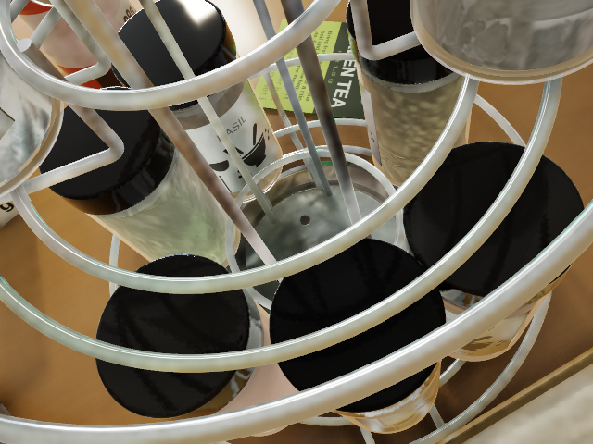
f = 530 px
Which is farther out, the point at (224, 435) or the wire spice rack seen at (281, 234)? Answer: The wire spice rack seen at (281, 234) is deeper.
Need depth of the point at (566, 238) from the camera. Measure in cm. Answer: Approximately 6 centimeters.
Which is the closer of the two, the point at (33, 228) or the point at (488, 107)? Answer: Closer: the point at (33, 228)
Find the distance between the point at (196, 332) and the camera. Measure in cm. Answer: Estimated at 14 centimeters.
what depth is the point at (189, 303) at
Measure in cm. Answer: I'd say 14 centimeters.
